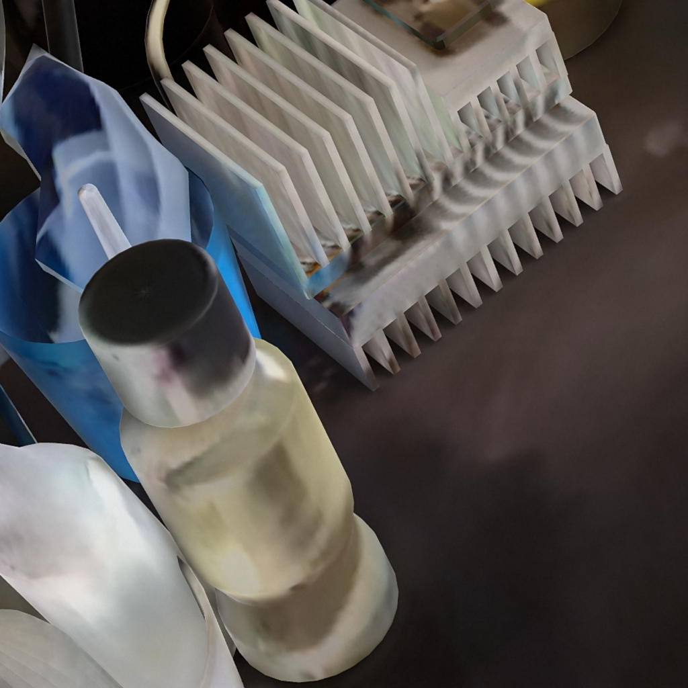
Camera-wise, the heat sinks at pixel 385,165 or the pale yellow liquid bottle at pixel 263,489, which is closer?
the pale yellow liquid bottle
Tell me the distance between the camera and the white rounded stick at pixel 103,224.
58.0 centimeters
Is the point at 299,128 less than 40 centimeters away from where the picture was taken?
no
Estimate how far from the lens the point at 151,559 is.
59.9 centimeters
Distance of the white rounded stick at pixel 103,224 relative to the heat sinks at pixel 385,165?
10.3 centimeters
The point at 55,103 — depth?
63.4 centimeters
